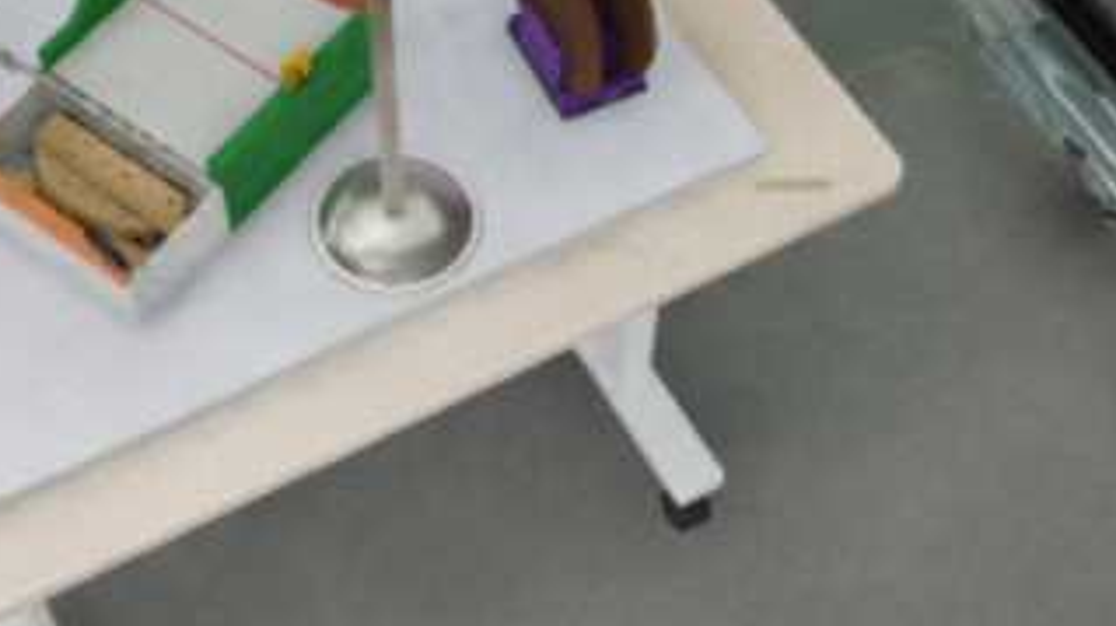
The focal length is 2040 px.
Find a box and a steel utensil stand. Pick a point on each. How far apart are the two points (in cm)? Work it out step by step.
Box: pixel (64, 246), depth ≈ 169.0 cm
Steel utensil stand: pixel (355, 211), depth ≈ 175.0 cm
Offset across the image ≈ 24.1 cm
Depth offset = 175.0 − 169.0 = 6.0 cm
Total distance = √(offset across the image² + depth offset²) = √(24.1² + 6.0²) = 24.8 cm
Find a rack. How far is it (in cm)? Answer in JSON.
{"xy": [533, 50], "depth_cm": 184.3}
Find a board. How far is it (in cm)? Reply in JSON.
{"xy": [250, 85], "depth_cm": 175.5}
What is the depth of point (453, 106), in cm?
183.1
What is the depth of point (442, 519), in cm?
228.8
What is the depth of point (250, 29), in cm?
179.3
